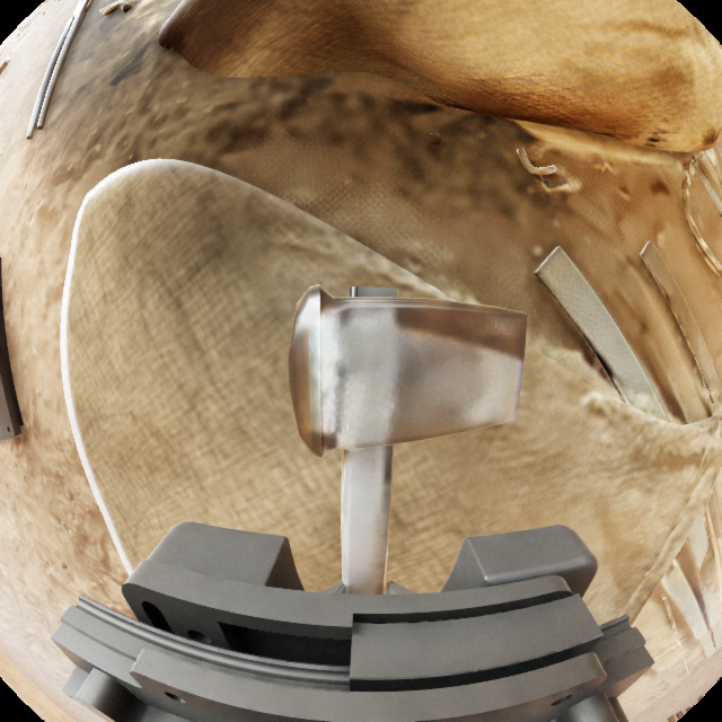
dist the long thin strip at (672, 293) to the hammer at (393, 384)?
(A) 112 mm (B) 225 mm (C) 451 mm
B
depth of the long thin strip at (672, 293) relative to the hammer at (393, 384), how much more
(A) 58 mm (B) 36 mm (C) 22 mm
A
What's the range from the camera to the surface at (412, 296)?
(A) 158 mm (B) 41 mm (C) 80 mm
A
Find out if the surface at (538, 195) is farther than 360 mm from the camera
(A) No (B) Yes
A
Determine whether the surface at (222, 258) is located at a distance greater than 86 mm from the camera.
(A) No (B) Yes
B
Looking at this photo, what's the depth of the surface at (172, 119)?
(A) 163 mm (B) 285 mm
A
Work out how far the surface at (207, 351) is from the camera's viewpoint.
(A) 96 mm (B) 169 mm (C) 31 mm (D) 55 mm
B
